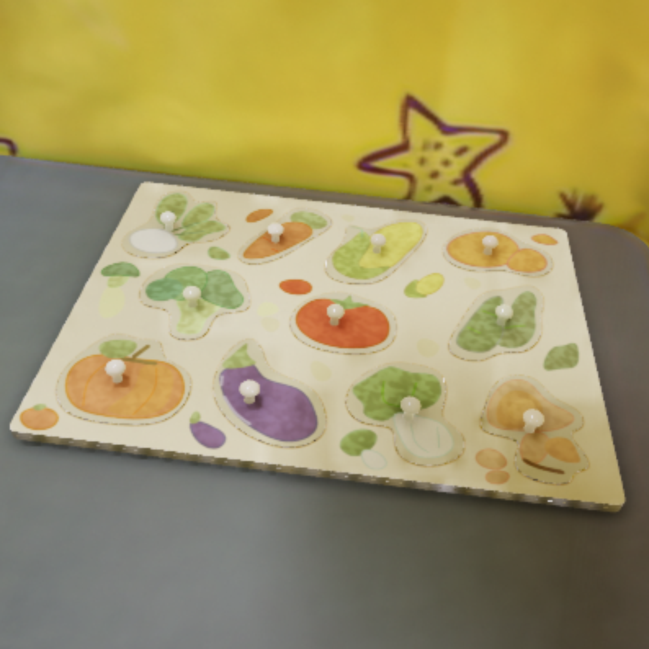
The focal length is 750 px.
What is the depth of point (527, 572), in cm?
32.9
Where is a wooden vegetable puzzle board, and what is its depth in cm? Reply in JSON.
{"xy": [355, 453], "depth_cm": 36.2}
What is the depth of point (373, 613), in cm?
31.1
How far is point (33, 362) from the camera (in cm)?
40.3
